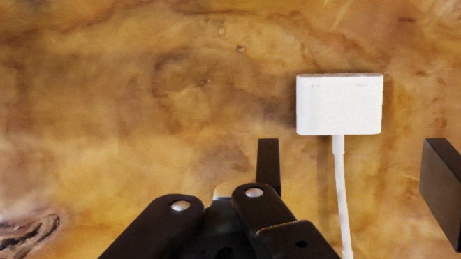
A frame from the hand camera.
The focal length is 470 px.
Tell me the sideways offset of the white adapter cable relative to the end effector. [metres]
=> 0.011 metres right.
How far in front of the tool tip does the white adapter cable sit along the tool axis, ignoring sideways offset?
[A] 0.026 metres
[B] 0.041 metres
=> B
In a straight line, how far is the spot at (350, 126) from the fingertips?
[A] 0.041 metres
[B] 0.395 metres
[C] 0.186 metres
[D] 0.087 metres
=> A
